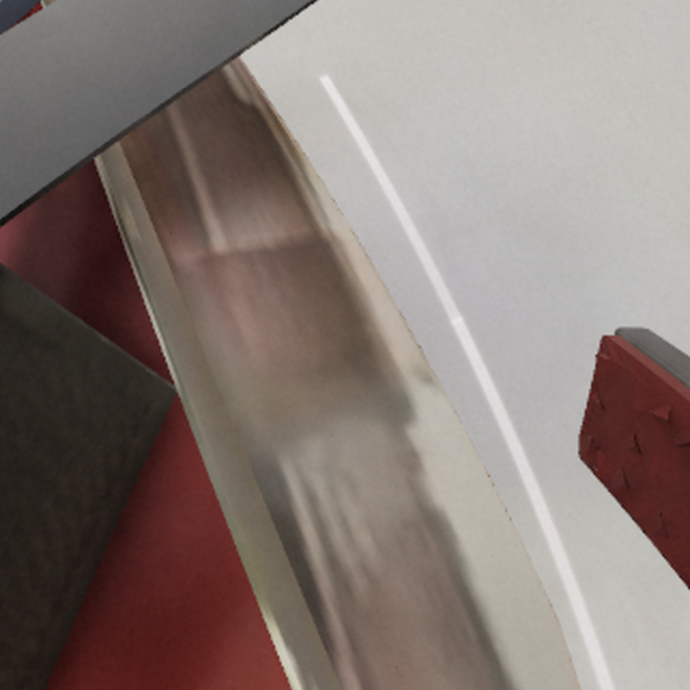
### For a straight-on approach to the spot at pixel <46, 104>, what lateral and vertical repositioning does the gripper need first (millimetres)?
left: 37; up: 34

### You're looking through the wrist camera. How would you move to aim straight at the spot at pixel <196, 641> (millimetres)?
left: 7; down: 68

### How far forward of the tool tip is the spot at pixel <46, 104>, along the tool axis (millimetres)? Leave out the unit.
78

